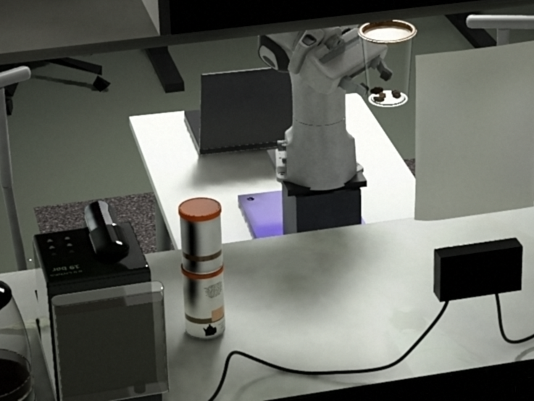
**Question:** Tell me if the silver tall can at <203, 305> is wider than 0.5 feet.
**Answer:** no

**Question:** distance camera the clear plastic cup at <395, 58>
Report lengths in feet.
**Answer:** 10.6 feet

